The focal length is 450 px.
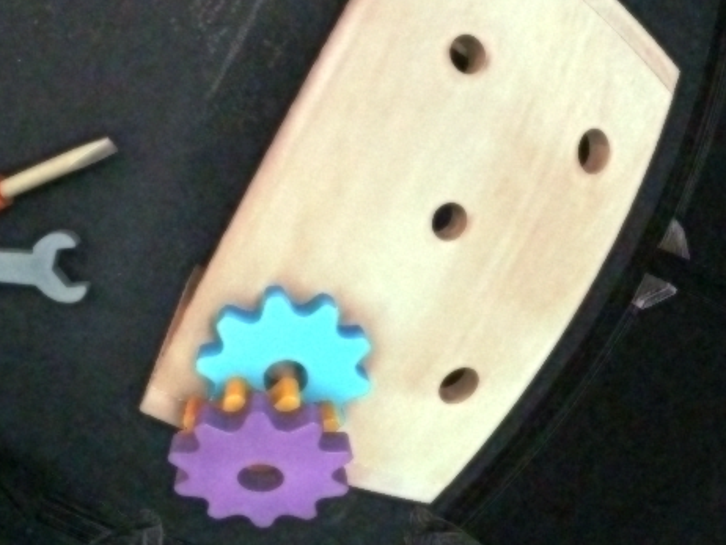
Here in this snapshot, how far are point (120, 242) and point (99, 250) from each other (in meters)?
0.015

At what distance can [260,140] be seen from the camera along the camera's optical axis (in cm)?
23.3

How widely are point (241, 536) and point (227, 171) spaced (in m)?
0.306

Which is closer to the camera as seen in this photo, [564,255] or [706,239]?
[564,255]

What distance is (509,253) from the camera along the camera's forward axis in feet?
0.470

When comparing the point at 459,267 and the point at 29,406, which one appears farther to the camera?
the point at 29,406

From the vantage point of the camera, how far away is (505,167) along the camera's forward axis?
5.23 inches

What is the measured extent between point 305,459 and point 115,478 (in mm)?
269

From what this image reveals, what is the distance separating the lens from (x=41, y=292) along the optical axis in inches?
9.10

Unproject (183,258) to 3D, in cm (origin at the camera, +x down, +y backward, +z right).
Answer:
(-0.7, -24.5, -10.4)

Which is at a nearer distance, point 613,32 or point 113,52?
point 613,32

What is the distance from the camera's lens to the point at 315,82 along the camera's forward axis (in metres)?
0.112

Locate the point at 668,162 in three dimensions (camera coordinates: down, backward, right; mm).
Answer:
(-78, -310, 260)

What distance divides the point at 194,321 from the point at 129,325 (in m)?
0.158

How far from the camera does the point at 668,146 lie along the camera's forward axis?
305 mm

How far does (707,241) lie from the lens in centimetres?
28.5

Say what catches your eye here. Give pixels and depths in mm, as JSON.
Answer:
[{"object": "purple gear", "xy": [211, 449], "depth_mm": 111}, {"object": "light blue gear", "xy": [238, 352], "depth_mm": 123}, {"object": "wooden bench", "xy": [527, 123], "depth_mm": 130}]

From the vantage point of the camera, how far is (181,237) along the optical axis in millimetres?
241
